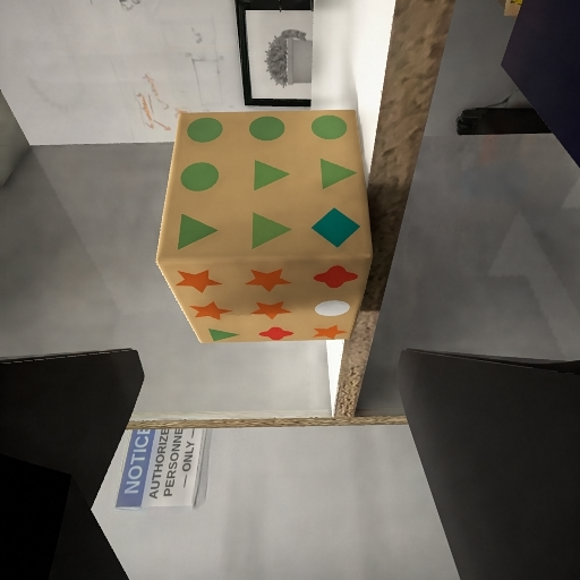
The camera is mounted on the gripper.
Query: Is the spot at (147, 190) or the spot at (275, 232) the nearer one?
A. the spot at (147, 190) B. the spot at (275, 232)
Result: B. the spot at (275, 232)
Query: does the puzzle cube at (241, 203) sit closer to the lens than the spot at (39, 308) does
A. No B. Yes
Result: B. Yes
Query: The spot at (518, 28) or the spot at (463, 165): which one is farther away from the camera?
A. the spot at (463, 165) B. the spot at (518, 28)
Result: A. the spot at (463, 165)
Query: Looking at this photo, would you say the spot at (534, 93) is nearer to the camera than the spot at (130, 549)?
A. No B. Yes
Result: B. Yes
